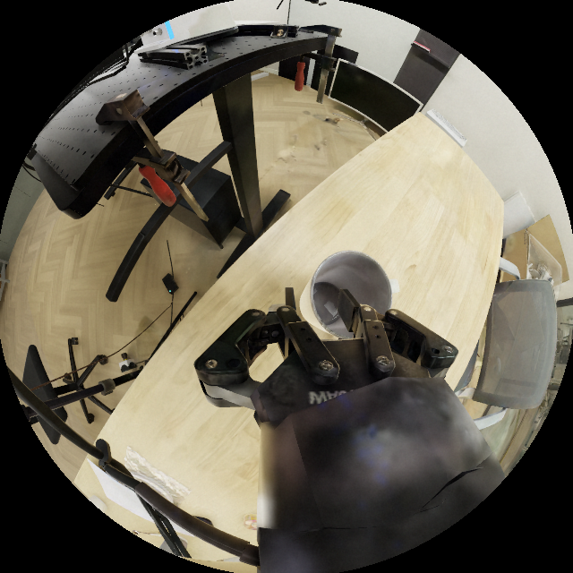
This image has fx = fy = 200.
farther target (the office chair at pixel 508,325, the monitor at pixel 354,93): the monitor
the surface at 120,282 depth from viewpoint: 11.5 inches
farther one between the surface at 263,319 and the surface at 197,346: the surface at 197,346
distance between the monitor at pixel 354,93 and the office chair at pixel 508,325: 71.7 inches
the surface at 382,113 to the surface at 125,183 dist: 80.4 inches
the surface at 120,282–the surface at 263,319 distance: 13.9 inches
